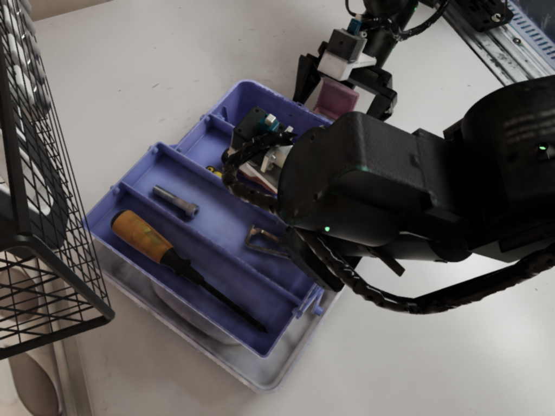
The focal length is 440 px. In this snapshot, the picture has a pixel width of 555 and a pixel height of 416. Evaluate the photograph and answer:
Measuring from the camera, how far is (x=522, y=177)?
0.20 m

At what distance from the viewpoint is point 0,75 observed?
0.16m

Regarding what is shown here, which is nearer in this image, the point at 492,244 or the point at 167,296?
the point at 492,244

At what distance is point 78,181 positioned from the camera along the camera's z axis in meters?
0.61

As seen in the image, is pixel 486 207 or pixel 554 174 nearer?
pixel 554 174

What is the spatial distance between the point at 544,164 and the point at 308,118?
0.40m

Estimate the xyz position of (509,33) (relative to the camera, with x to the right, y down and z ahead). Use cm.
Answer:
(38.9, -29.2, 73.2)

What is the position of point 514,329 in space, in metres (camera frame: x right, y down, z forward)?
(0.278, 0.143, 0.515)

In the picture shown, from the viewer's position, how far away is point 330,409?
1.564 ft

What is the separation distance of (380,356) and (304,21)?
555mm

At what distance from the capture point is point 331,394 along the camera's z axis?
1.586ft

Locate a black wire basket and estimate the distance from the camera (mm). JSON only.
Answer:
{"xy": [44, 252], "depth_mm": 134}

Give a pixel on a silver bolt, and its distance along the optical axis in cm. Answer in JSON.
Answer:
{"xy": [184, 205], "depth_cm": 45.2}

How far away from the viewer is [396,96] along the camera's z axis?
0.55m

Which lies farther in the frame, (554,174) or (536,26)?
(536,26)

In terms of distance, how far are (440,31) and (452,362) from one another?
0.54m

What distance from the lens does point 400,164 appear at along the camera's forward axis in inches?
8.72

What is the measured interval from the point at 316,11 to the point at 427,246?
62.4 centimetres

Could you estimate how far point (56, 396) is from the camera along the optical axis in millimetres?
491

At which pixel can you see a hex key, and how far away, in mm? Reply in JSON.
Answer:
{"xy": [274, 252], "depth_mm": 434}
